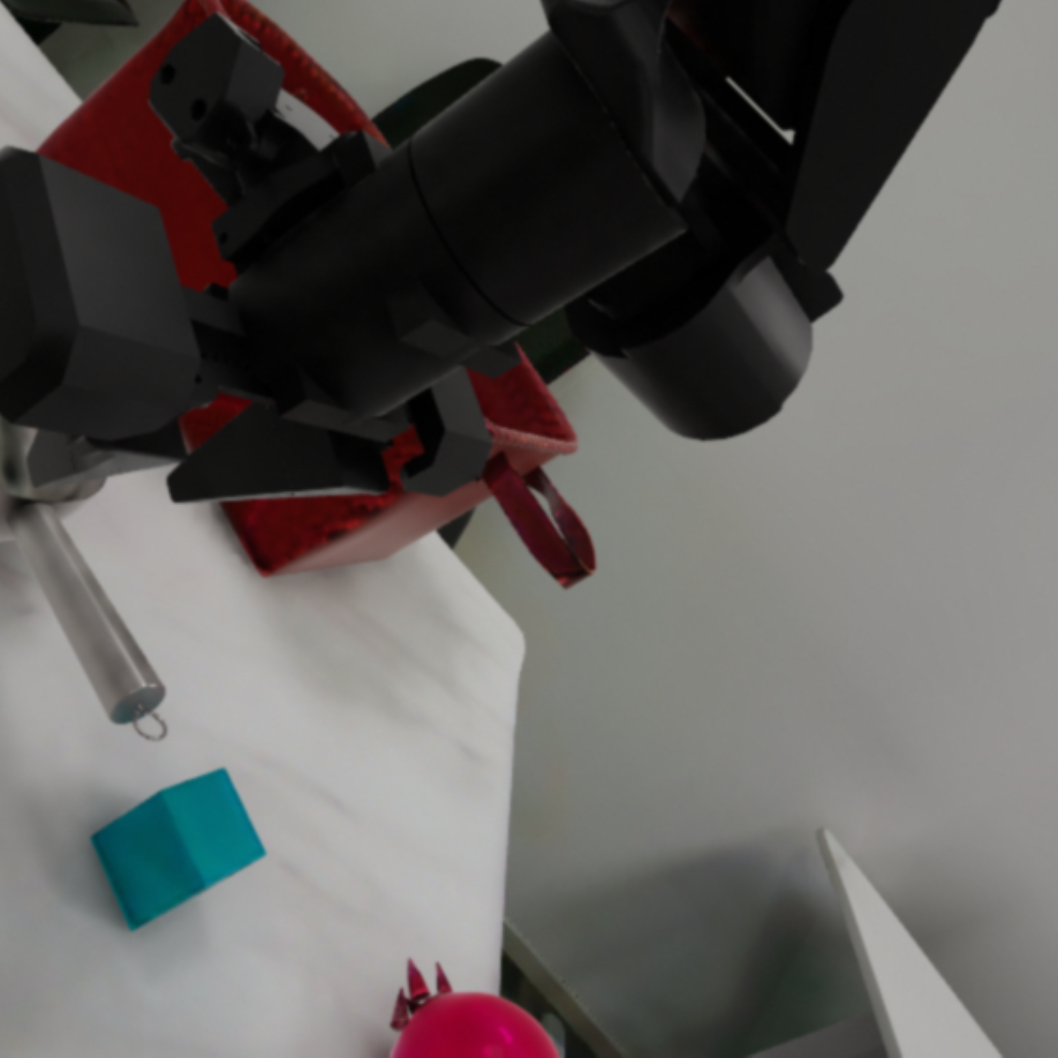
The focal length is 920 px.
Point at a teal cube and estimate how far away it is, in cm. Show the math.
Pixel: (160, 854)
Edge pixels: (149, 797), (201, 892)
Size in the image = √((201 - 149)² + (892 - 797)²) = 108 px
True size ≈ 4.0 cm
Depth = focal length · true size / size in the image = 920 · 4.0 / 108 = 34.1 cm
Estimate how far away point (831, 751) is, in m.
1.675
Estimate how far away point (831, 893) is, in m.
1.781
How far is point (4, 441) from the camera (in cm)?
42.6
